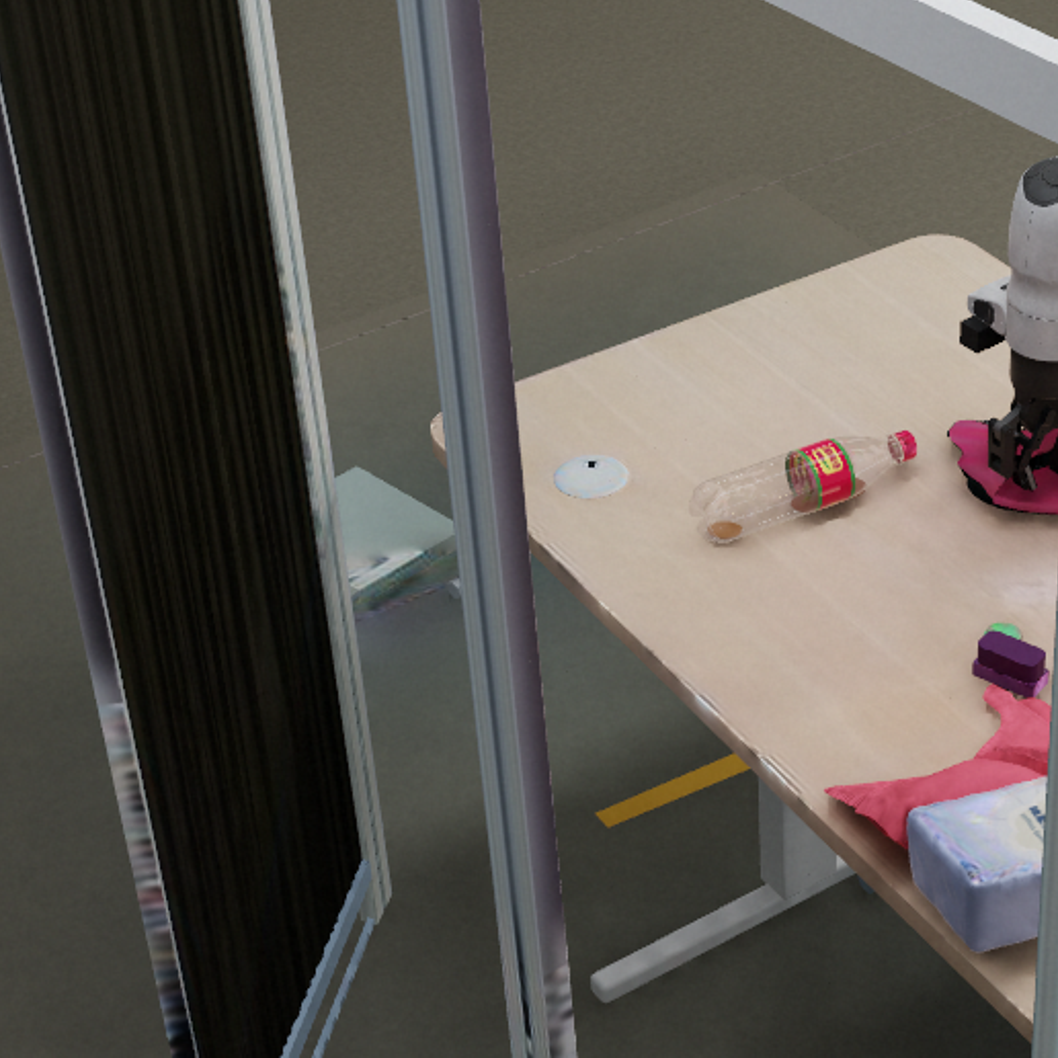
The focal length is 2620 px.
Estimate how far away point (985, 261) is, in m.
2.98
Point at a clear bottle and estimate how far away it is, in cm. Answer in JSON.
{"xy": [812, 491], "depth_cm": 255.5}
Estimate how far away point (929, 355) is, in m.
2.82
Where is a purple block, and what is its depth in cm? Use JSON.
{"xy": [1005, 663], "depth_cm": 234.7}
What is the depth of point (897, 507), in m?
2.60
